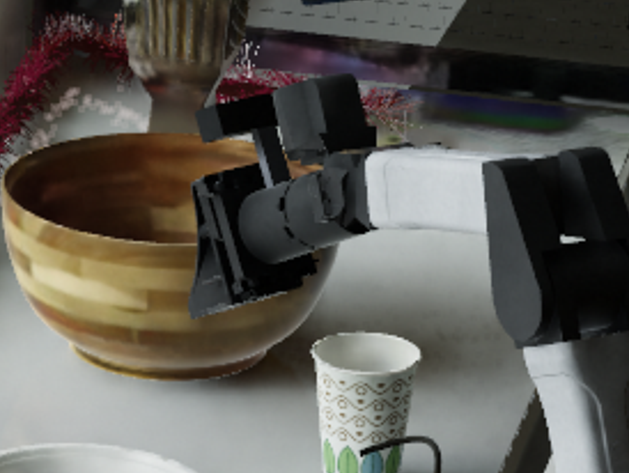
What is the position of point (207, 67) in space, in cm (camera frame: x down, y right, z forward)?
(-16.1, -10.2, 381.5)

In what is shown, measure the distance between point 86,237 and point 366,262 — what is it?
463 millimetres

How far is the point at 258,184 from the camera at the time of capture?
3.060 metres

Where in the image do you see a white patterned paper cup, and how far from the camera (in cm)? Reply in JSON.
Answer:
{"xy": [354, 386], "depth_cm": 315.7}

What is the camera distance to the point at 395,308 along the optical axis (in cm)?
360.7

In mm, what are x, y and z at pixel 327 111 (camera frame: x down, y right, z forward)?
(-93, 9, 2961)

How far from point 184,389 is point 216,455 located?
0.146 meters

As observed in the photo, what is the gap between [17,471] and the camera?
10.470ft

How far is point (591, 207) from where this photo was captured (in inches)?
107.38

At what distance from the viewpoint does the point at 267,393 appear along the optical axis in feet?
11.156

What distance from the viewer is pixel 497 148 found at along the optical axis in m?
4.046

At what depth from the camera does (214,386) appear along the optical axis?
3.410m

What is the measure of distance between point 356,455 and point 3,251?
631mm

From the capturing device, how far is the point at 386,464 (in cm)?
319.4

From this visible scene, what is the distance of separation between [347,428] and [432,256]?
0.590 meters

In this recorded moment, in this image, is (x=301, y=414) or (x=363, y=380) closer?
(x=363, y=380)

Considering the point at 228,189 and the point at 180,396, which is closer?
the point at 228,189

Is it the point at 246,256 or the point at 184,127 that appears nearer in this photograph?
the point at 246,256
